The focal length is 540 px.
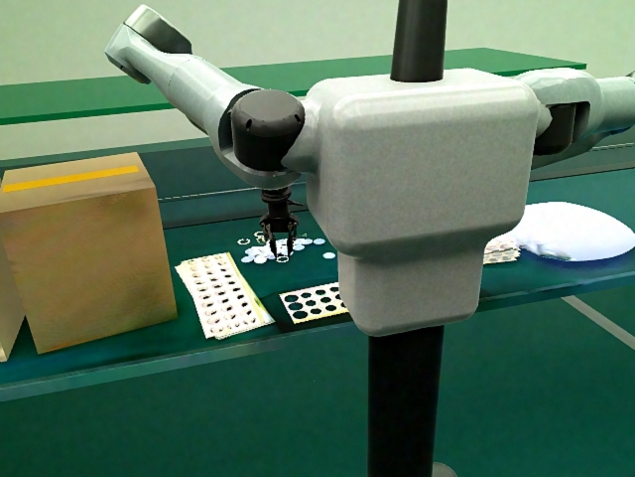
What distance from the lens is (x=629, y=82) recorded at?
2.891 ft

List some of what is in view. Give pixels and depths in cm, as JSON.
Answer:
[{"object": "white holed sheet", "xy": [317, 305], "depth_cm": 118.2}, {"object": "white perforated sheet", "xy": [254, 315], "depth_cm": 114.6}, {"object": "brown cardboard box", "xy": [82, 265], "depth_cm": 103.2}]

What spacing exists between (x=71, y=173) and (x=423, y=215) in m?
0.776

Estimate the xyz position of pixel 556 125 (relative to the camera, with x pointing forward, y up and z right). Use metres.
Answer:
(0.793, 0.166, 0.352)

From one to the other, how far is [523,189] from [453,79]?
18.3cm

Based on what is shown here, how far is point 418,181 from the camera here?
70.7cm

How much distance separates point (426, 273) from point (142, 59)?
21.73 inches

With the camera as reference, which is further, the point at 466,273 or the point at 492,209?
the point at 466,273

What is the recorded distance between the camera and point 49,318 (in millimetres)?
1044

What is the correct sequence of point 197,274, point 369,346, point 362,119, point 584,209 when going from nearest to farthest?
1. point 362,119
2. point 369,346
3. point 197,274
4. point 584,209

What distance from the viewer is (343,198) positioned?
0.701 m

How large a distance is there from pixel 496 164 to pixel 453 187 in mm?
66

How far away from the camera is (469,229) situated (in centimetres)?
76.1

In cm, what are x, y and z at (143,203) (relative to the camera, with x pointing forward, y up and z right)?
(103.4, 6.8, -33.5)

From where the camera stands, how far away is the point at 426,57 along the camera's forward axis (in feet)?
2.364

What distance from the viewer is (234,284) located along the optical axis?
126.6cm

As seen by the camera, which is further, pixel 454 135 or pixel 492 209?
pixel 492 209

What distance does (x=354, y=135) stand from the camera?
661 mm
